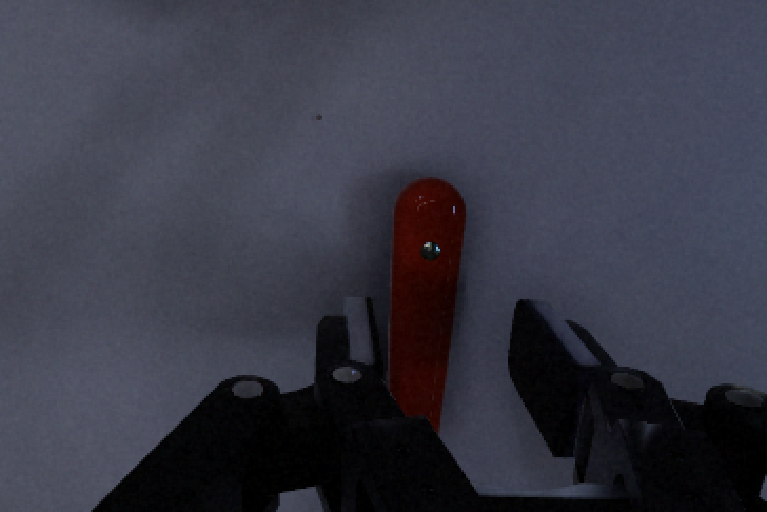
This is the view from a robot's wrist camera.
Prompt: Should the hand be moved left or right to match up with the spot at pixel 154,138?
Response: Left.

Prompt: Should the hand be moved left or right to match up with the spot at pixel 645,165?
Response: Right.

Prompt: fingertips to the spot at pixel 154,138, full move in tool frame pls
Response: Left: 7.2 cm, then up: 4.6 cm, then forward: 1.4 cm.

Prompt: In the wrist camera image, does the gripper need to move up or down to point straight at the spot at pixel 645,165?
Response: Up.

